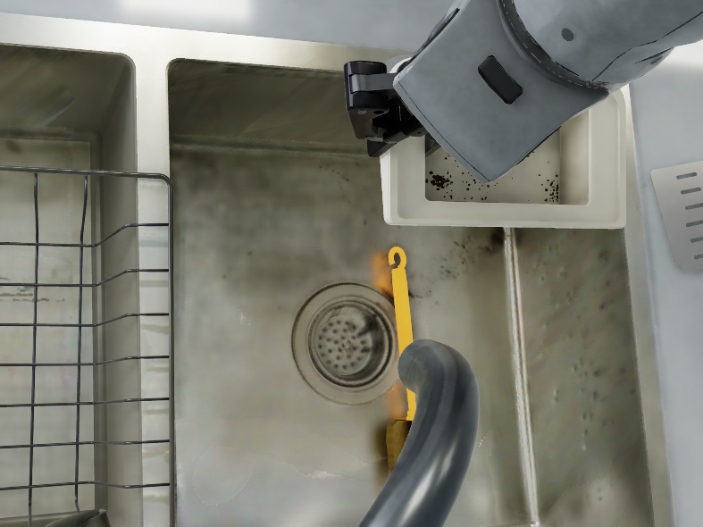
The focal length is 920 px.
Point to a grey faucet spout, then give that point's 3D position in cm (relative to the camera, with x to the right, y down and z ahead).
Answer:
(443,411), at (3.1, 5.0, 31.1)

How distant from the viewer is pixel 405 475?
0.953 feet

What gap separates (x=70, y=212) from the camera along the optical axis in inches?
30.66

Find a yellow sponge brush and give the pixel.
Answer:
(401, 316)

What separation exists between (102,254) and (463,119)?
1.528 ft

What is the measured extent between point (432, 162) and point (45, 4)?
0.938 feet

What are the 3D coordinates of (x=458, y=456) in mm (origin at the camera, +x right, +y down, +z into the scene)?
(35, 63, 299)

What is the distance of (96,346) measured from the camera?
766 millimetres

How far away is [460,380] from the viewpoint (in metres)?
0.328

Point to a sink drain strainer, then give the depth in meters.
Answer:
(362,353), 0.871 meters

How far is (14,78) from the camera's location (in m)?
0.674

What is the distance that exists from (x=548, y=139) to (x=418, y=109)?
0.294 m

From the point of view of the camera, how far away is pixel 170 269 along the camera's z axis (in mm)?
627

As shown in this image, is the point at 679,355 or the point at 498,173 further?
the point at 679,355

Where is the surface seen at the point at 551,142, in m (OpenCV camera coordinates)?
(0.146, -0.088, 0.669)

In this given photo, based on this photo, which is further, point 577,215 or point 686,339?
point 686,339

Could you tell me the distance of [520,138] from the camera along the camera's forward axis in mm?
397

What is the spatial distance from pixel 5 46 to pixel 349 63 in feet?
0.862

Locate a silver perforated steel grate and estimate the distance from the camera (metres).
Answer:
(683, 247), 0.776 metres

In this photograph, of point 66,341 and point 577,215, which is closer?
point 577,215

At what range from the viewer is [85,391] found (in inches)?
29.83
